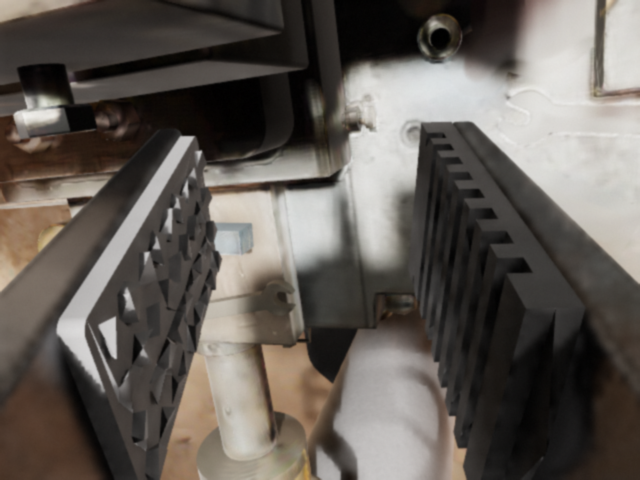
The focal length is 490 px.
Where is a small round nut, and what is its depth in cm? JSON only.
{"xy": [447, 24], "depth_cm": 21.0}
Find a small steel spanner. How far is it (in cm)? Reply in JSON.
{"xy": [219, 309], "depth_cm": 26.9}
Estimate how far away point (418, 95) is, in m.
0.231
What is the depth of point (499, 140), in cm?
22.7
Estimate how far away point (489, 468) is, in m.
0.042
